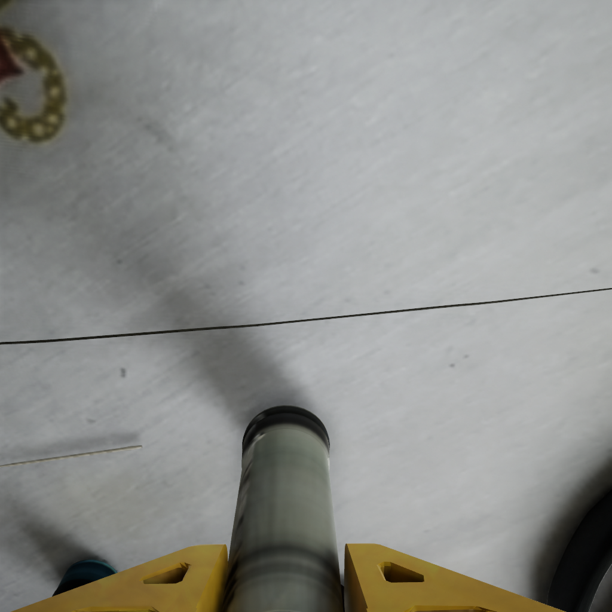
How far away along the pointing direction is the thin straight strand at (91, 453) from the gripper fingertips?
Looks like 0.044 m.
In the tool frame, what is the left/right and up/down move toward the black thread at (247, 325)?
Move the gripper 0.006 m to the left and 0.035 m up.
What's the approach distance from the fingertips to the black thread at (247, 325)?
I'd say 0.016 m.
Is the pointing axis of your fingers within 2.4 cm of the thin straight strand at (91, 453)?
No
